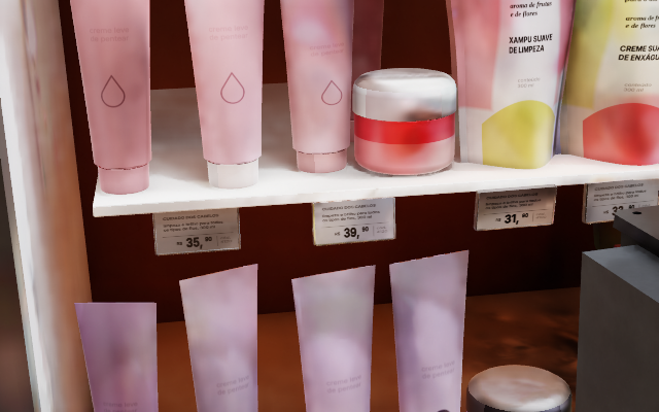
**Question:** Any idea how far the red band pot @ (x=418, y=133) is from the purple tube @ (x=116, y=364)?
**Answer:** approximately 303 millimeters

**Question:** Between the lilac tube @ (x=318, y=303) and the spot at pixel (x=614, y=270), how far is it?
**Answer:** approximately 281 millimeters

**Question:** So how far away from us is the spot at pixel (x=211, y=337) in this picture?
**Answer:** approximately 865 millimeters

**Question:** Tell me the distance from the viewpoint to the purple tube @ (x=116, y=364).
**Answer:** approximately 864 millimeters

